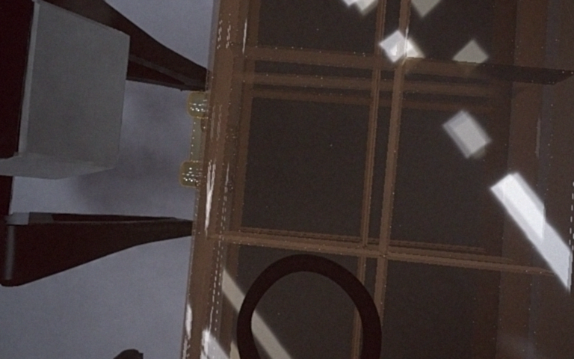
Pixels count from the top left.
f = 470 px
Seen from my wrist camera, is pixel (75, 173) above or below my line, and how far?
Up: 31mm
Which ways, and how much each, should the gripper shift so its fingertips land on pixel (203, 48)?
Left: 60mm / up: 9mm / forward: 200mm
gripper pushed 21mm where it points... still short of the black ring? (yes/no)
Yes
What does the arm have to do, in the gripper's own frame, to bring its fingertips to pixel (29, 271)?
Left: 87mm / down: 18mm / forward: 47mm
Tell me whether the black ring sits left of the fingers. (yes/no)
No
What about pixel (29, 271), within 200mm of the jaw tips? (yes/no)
Yes
